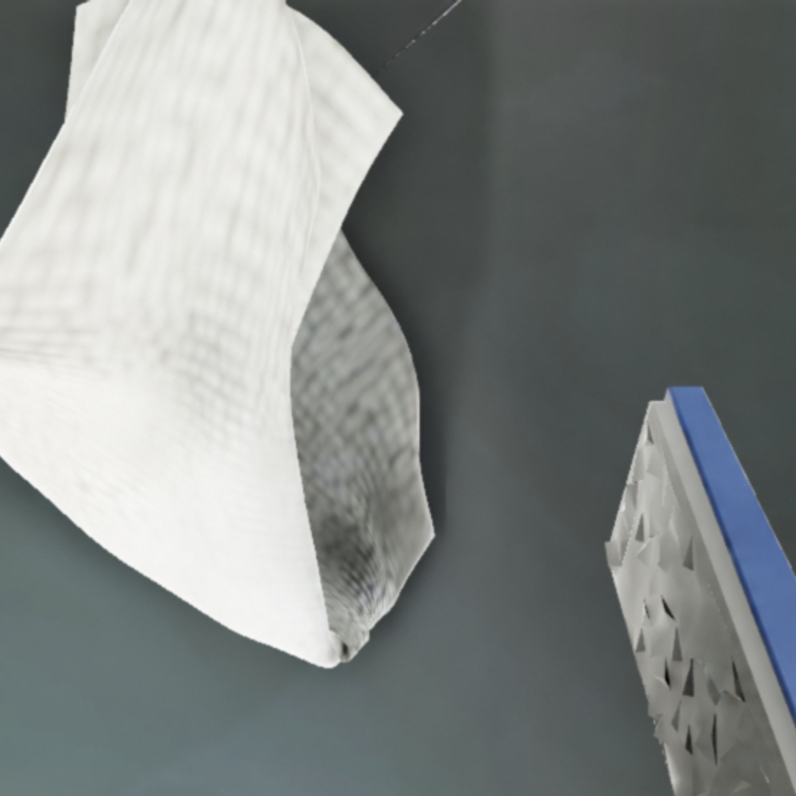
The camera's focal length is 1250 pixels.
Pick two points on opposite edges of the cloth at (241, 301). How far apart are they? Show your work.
Real size ≈ 10.2 cm
Edges: (128, 564), (349, 54)
Size in pixels = sqrt((349 - 128)^2 + (564 - 54)^2) = 556 px
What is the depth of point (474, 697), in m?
0.29
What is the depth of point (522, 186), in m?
0.27
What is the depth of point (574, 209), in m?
0.27
